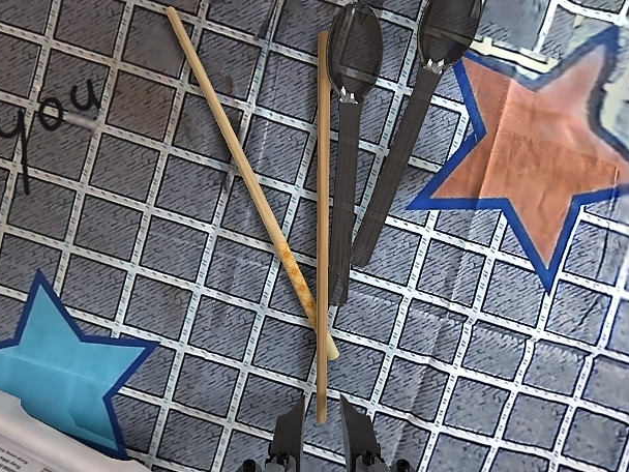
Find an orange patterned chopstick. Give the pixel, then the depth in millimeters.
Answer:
[234,149], 201 millimeters

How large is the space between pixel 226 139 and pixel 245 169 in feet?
0.073

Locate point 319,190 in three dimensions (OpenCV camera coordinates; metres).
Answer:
(0.003, -0.027, 0.198)

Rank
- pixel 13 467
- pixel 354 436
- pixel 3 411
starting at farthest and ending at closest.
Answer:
pixel 3 411 → pixel 13 467 → pixel 354 436

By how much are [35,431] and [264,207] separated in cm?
19.8

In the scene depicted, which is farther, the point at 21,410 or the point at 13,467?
the point at 21,410

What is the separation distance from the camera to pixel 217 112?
0.200m

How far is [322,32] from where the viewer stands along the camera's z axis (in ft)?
0.646

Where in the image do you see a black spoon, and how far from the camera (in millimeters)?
(356, 52), 202 millimeters

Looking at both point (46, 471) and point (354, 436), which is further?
point (46, 471)

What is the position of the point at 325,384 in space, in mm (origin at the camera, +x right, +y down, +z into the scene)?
(7, 92, 200)

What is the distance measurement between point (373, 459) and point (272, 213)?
13.7cm

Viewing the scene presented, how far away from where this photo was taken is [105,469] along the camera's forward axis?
0.201m

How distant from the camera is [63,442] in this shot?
0.203 m

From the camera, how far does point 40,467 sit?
189mm

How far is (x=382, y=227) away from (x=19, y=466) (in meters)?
0.252

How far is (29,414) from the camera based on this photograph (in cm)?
21.1

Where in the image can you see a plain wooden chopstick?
(321,375)

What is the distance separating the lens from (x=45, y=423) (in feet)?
0.692

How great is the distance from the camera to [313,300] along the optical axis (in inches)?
8.13
